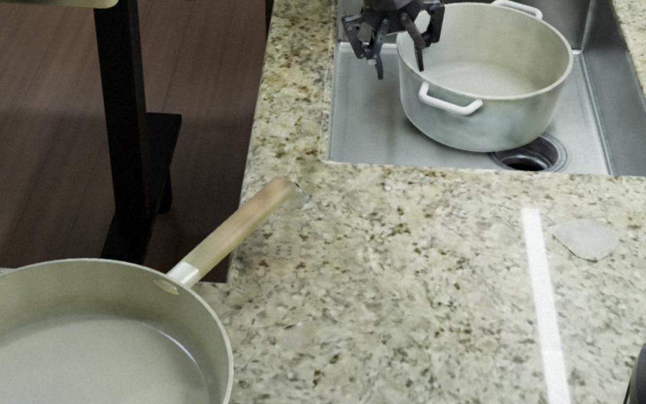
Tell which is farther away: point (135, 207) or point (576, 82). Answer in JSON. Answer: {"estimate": "point (135, 207)"}
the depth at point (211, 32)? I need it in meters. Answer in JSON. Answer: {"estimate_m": 3.12}
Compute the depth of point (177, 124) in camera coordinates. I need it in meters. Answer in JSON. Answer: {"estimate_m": 2.33}
